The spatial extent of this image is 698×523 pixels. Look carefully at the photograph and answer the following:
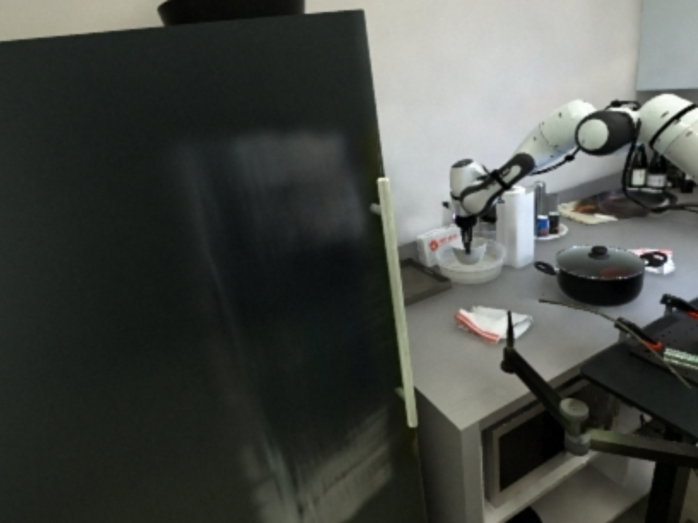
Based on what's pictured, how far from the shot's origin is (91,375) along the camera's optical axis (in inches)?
24.92

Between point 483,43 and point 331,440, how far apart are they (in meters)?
1.525

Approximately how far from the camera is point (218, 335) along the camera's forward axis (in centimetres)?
69.9

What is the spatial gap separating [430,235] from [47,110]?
137.1 centimetres

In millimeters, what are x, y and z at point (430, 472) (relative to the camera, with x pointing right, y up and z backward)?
(221, -568, -1199)

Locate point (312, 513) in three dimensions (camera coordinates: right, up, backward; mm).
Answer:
(-75, -512, -908)

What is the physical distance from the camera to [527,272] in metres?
1.577

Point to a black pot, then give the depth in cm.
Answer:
(597, 296), 128.6 cm

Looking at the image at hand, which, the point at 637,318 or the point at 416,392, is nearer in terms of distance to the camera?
the point at 416,392

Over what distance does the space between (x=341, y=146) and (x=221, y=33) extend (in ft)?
0.789

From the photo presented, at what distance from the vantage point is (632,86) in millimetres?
2084

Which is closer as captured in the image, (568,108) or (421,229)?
(568,108)

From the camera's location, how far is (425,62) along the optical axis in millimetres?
1537

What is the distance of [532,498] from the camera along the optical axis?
49.02 inches

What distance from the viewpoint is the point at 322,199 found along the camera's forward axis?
71.1 cm

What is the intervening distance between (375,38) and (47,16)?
0.943 meters

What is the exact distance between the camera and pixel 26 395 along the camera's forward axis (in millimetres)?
605

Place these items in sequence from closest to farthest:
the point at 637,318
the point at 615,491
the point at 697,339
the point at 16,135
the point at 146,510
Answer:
the point at 16,135, the point at 146,510, the point at 697,339, the point at 637,318, the point at 615,491
